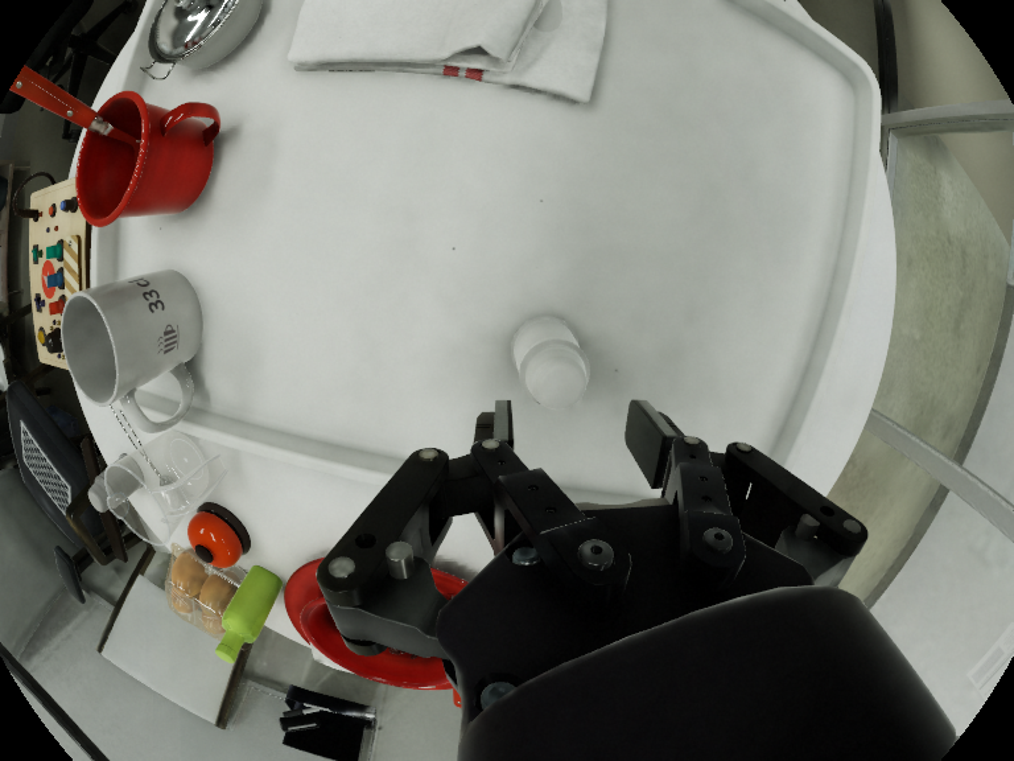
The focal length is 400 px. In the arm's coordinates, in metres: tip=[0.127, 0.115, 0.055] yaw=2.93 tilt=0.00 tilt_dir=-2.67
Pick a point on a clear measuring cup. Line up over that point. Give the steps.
Clear measuring cup: pixel (164, 489)
Where the gripper would land: (557, 390)
Error right in the picture ≈ -0.282 m
Error up in the picture ≈ -0.081 m
Picture right, in the arm's axes = (cos(yaw), sin(yaw)) = (cos(2.93), sin(2.93)) = (-0.978, 0.210)
Picture up, in the arm's axes = (-sin(yaw), cos(yaw)) = (-0.210, -0.978)
Move = error right · picture right + error up · picture up = -0.282 · (-0.978, 0.210) + (-0.081) · (-0.210, -0.978) = (0.293, 0.020) m
Target = tip + move = (0.127, 0.115) + (0.293, 0.020) = (0.420, 0.135) m
Length of the move = √(0.293² + 0.020²) = 0.294 m
Lined up before moving (within 0.02 m)? 0.294 ≥ 0.02, so no
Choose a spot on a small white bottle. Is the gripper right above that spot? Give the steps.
Small white bottle: pixel (545, 346)
Where the gripper would land: (557, 390)
Error right in the picture ≈ -0.005 m
Error up in the picture ≈ 0.018 m
Picture right, in the arm's axes = (cos(yaw), sin(yaw)) = (cos(2.93), sin(2.93)) = (-0.978, 0.210)
Picture up, in the arm's axes = (-sin(yaw), cos(yaw)) = (-0.210, -0.978)
Move = error right · picture right + error up · picture up = -0.005 · (-0.978, 0.210) + 0.018 · (-0.210, -0.978) = (0.001, -0.019) m
Target = tip + move = (0.127, 0.115) + (0.001, -0.019) = (0.128, 0.096) m
Length of the move = √(0.001² + (-0.019)²) = 0.019 m
Lined up (within 0.02 m)? 0.019 < 0.02, so yes
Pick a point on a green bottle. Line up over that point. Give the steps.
Green bottle: pixel (244, 624)
Where the gripper would land: (557, 390)
Error right in the picture ≈ -0.274 m
Error up in the picture ≈ -0.245 m
Picture right, in the arm's axes = (cos(yaw), sin(yaw)) = (cos(2.93), sin(2.93)) = (-0.978, 0.210)
Picture up, in the arm's axes = (-sin(yaw), cos(yaw)) = (-0.210, -0.978)
Move = error right · picture right + error up · picture up = -0.274 · (-0.978, 0.210) + (-0.245) · (-0.210, -0.978) = (0.319, 0.182) m
Target = tip + move = (0.127, 0.115) + (0.319, 0.182) = (0.446, 0.297) m
Length of the move = √(0.319² + 0.182²) = 0.367 m
Lined up before moving (within 0.02 m)? 0.367 ≥ 0.02, so no
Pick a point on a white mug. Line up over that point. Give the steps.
White mug: pixel (110, 320)
Where the gripper would land: (557, 390)
Error right in the picture ≈ -0.271 m
Error up in the picture ≈ 0.050 m
Picture right, in the arm's axes = (cos(yaw), sin(yaw)) = (cos(2.93), sin(2.93)) = (-0.978, 0.210)
Picture up, in the arm's axes = (-sin(yaw), cos(yaw)) = (-0.210, -0.978)
Move = error right · picture right + error up · picture up = -0.271 · (-0.978, 0.210) + 0.050 · (-0.210, -0.978) = (0.255, -0.106) m
Target = tip + move = (0.127, 0.115) + (0.255, -0.106) = (0.382, 0.009) m
Length of the move = √(0.255² + (-0.106)²) = 0.276 m
Lined up before moving (within 0.02 m)? 0.276 ≥ 0.02, so no
